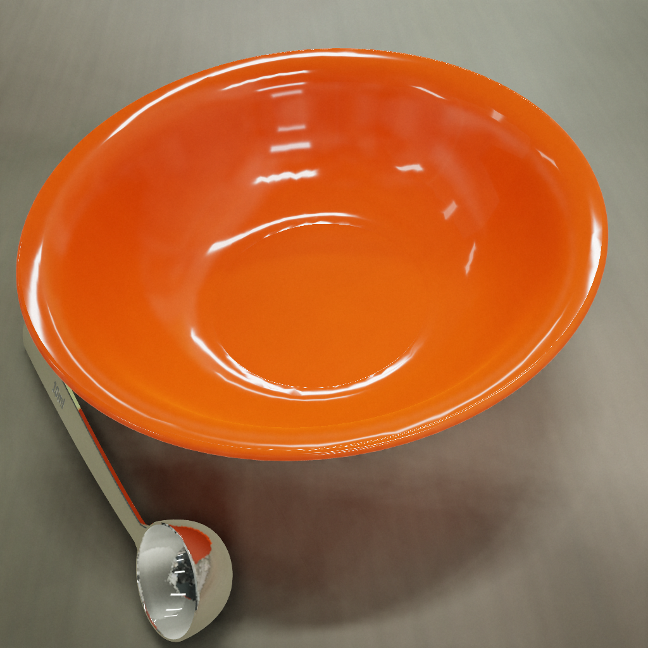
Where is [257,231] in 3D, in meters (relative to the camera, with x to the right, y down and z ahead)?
(-0.026, -0.036, 0.254)

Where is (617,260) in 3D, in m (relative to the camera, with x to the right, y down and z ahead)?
(0.111, -0.024, 0.246)

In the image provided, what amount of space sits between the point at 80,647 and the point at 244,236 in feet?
0.486

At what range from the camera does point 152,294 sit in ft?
0.743

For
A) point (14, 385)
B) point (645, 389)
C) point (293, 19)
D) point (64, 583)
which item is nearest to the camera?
point (64, 583)

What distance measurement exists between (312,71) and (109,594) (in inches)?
7.57

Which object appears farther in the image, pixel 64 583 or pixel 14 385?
pixel 14 385

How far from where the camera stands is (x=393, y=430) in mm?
146

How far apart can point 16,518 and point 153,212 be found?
113 millimetres

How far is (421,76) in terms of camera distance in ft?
0.779

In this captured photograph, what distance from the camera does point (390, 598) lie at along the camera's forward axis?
0.580 feet

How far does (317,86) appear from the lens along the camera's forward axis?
0.249m

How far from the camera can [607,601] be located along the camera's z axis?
17.2cm

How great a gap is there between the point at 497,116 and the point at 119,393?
0.504 ft

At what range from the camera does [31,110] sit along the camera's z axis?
1.146 ft

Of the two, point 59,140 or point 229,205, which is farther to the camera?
point 59,140

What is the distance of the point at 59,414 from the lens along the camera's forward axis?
21.5 centimetres
